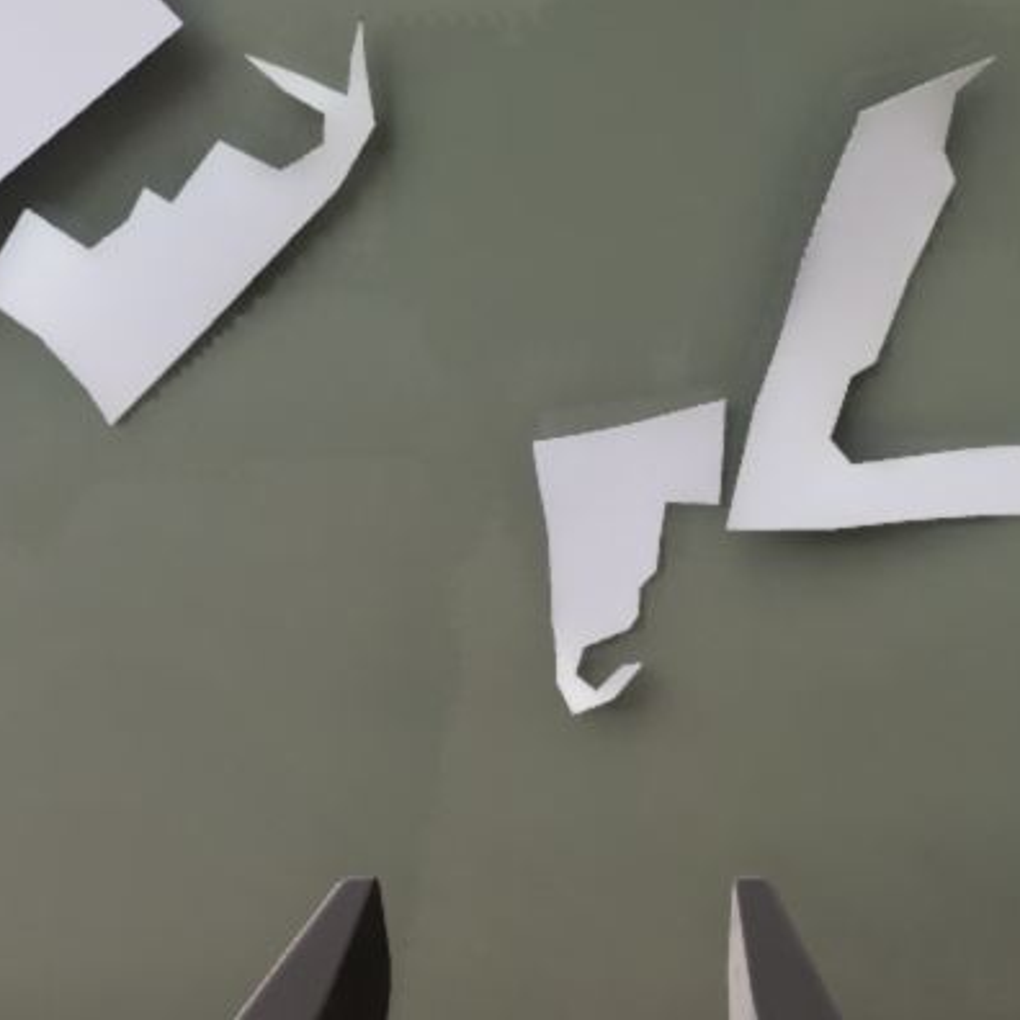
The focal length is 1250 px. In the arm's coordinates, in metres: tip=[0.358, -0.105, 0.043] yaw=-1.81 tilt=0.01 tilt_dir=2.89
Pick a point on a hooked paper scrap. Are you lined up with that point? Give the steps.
Hooked paper scrap: at (606, 511)
Spot straight below the gripper: (579, 583)
Gap right in the image ≈ 0.003 m
Gap up in the image ≈ 0.011 m
Image right, in the arm's axes = (cos(yaw), sin(yaw)) = (cos(-1.81), sin(-1.81)) = (-0.237, -0.972)
Image up, in the arm's axes = (-sin(yaw), cos(yaw)) = (0.972, -0.237)
Move = gap right · image right + gap up · image up = 0.003 · (-0.237, -0.972) + 0.011 · (0.972, -0.237) = (0.010, -0.006) m
New position = tip + move = (0.358, -0.105) + (0.010, -0.006) = (0.368, -0.111) m
Length of the move = √(0.010² + (-0.006)²) = 0.012 m
Lined up (within 0.02 m)? 0.012 < 0.02, so yes
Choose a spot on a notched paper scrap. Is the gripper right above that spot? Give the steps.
Notched paper scrap: at (142, 279)
Spot straight below the gripper: (579, 583)
Gap right in the image ≈ -0.045 m
Gap up in the image ≈ 0.042 m
Image right, in the arm's axes = (cos(yaw), sin(yaw)) = (cos(-1.81), sin(-1.81)) = (-0.237, -0.972)
Image up, in the arm's axes = (-sin(yaw), cos(yaw)) = (0.972, -0.237)
Move = gap right · image right + gap up · image up = -0.045 · (-0.237, -0.972) + 0.042 · (0.972, -0.237) = (0.051, 0.034) m
New position = tip + move = (0.358, -0.105) + (0.051, 0.034) = (0.409, -0.071) m
Length of the move = √(0.051² + 0.034²) = 0.061 m
Lined up (within 0.02 m)? 0.061 ≥ 0.02, so no
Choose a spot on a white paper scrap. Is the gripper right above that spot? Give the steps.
White paper scrap: at (869, 207)
Spot straight below the gripper: (579, 583)
Gap right in the image ≈ 0.032 m
Gap up in the image ≈ 0.051 m
Image right, in the arm's axes = (cos(yaw), sin(yaw)) = (cos(-1.81), sin(-1.81)) = (-0.237, -0.972)
Image up, in the arm's axes = (-sin(yaw), cos(yaw)) = (0.972, -0.237)
Move = gap right · image right + gap up · image up = 0.032 · (-0.237, -0.972) + 0.051 · (0.972, -0.237) = (0.042, -0.043) m
New position = tip + move = (0.358, -0.105) + (0.042, -0.043) = (0.400, -0.148) m
Length of the move = √(0.042² + (-0.043)²) = 0.060 m
Lined up (within 0.02 m)? 0.060 ≥ 0.02, so no
